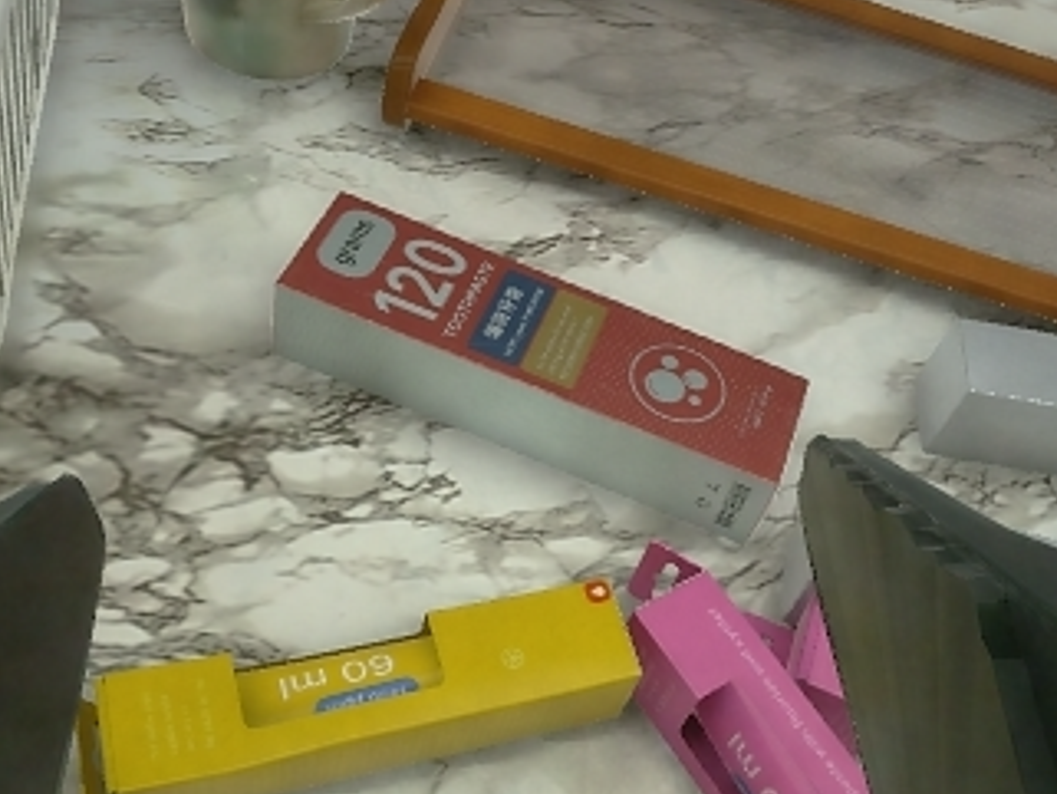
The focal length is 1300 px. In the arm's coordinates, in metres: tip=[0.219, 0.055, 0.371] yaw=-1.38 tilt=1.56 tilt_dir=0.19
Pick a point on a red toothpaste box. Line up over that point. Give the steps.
Red toothpaste box: at (716, 420)
Spot straight below the gripper: below the image
Error right in the image: about 0.131 m
Error up in the image: about 0.188 m
Image right, in the arm's axes = (cos(yaw), sin(yaw)) = (cos(-1.38), sin(-1.38)) = (0.190, -0.982)
Image up, in the arm's axes = (-sin(yaw), cos(yaw)) = (0.982, 0.190)
Move = error right * image right + error up * image up = 0.131 * (0.190, -0.982) + 0.188 * (0.982, 0.190) = (0.210, -0.093) m
Target = tip + move = (0.219, 0.055) + (0.210, -0.093) = (0.429, -0.038) m
Length of the move = sqrt(0.210^2 + (-0.093)^2) = 0.230 m
Lined up to begin with (within 0.02 m)? 0.230 >= 0.02, so no
